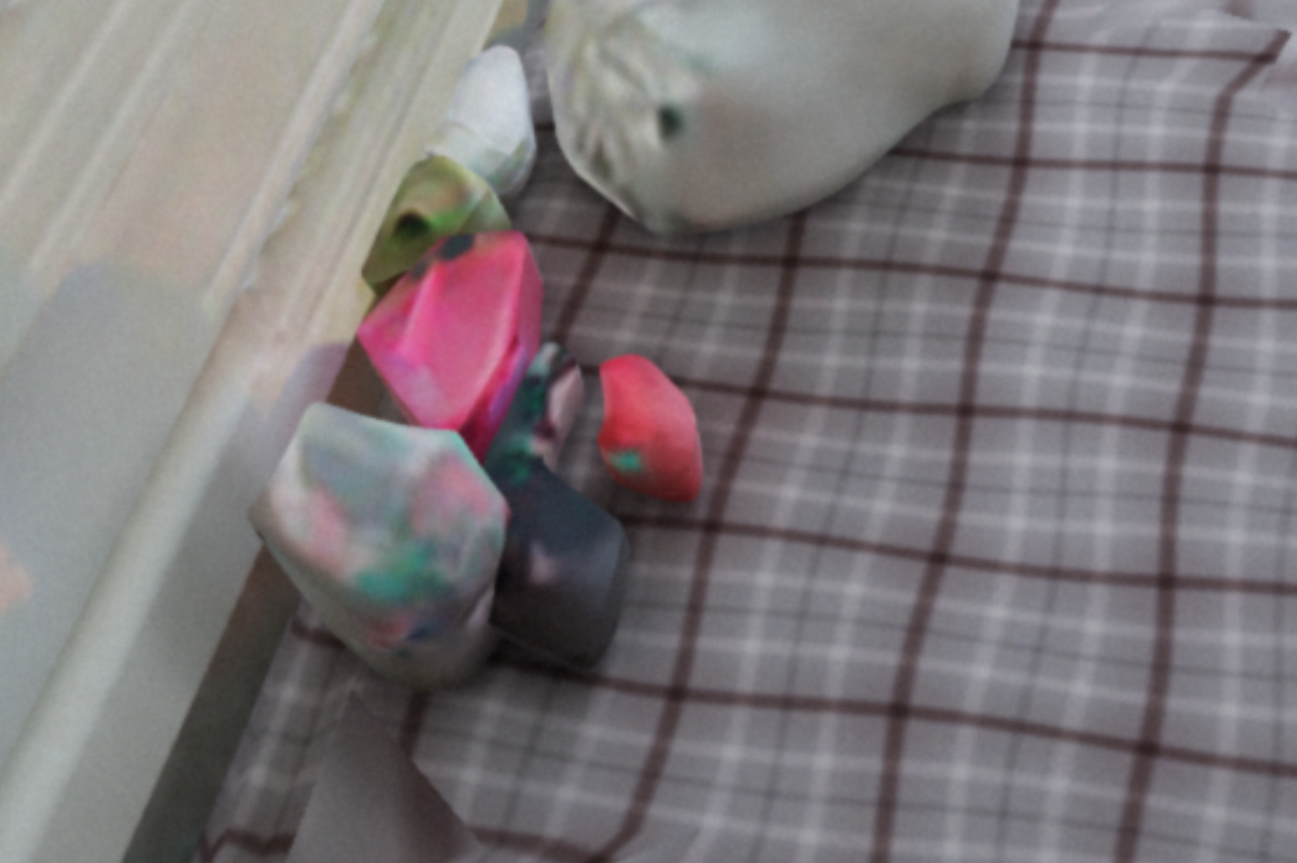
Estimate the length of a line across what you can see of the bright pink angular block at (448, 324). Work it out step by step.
Real size ≈ 5.6 cm
Endpoints: (387, 295), (529, 363)
Size in pixels = sqrt((529 - 387)^2 + (363 - 295)^2) = 157 px
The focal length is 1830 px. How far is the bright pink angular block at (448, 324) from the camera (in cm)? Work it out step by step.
Distance from the camera = focal length * real size / size in pixels = 1830 * 5.6 / 157 = 65.3 cm
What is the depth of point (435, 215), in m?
0.688
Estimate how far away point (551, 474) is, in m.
0.627
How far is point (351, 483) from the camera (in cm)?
55.8
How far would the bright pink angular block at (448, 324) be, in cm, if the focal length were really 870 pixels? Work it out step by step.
Distance from the camera = focal length * real size / size in pixels = 870 * 5.6 / 157 = 31.0 cm
